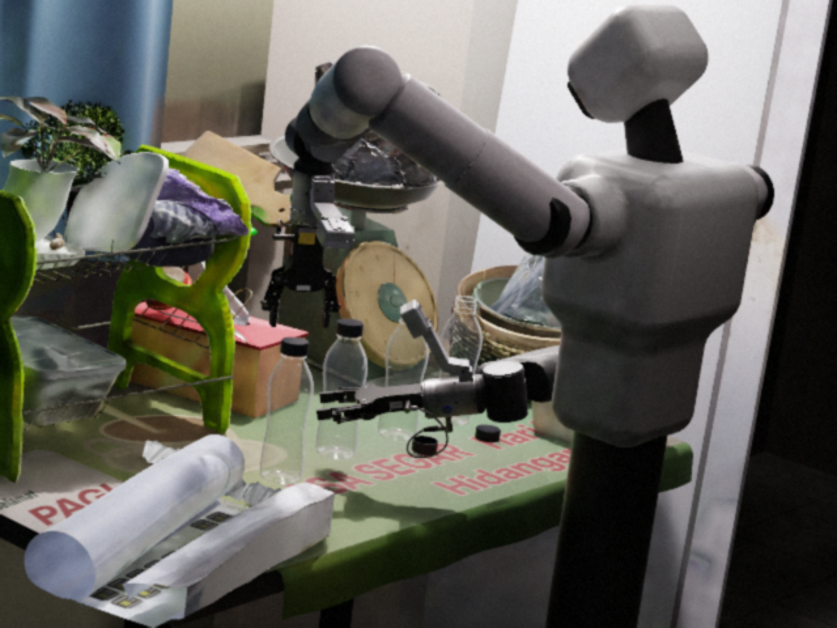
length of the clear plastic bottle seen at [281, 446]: 0.2 m
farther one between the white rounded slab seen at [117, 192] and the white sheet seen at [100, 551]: the white rounded slab
